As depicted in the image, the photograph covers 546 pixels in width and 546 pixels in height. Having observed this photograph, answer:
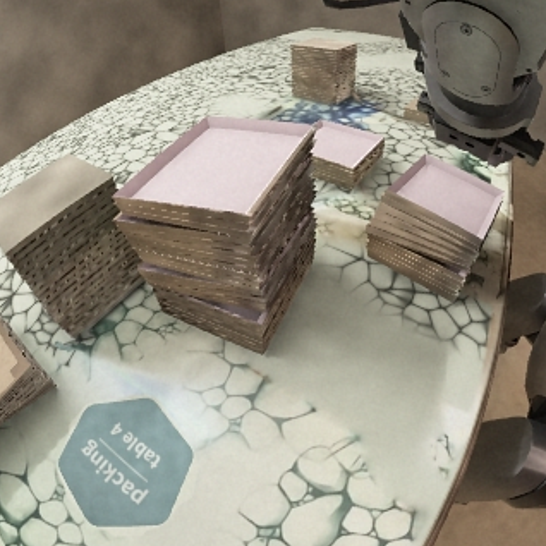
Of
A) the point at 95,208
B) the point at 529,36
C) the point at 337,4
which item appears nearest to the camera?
the point at 529,36

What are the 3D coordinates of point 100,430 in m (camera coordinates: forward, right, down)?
(0.224, -0.132, 0.124)

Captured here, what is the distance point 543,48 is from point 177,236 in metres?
0.207

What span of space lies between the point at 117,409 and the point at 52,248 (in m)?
0.136

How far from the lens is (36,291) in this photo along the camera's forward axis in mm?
228

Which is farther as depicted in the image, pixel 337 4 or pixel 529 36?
pixel 337 4

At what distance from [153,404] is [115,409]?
0.106 feet

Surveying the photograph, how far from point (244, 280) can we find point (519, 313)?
400 mm

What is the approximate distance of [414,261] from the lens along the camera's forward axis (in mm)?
291

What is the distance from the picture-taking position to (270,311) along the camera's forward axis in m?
0.251

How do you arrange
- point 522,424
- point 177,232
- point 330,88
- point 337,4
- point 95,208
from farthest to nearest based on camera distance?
1. point 330,88
2. point 522,424
3. point 95,208
4. point 177,232
5. point 337,4

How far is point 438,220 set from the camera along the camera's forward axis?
0.857ft

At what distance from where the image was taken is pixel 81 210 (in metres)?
0.236

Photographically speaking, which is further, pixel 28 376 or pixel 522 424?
pixel 522 424

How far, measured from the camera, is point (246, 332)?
0.833 ft

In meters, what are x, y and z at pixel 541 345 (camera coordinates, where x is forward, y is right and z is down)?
(0.310, 0.313, 0.090)

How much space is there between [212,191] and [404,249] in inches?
7.06

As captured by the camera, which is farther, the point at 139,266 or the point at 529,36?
the point at 139,266

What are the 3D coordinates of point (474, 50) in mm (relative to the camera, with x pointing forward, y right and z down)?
(81, 66, -70)

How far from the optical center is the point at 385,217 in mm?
291

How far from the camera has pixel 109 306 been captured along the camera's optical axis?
0.994ft

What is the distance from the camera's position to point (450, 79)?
0.108 metres
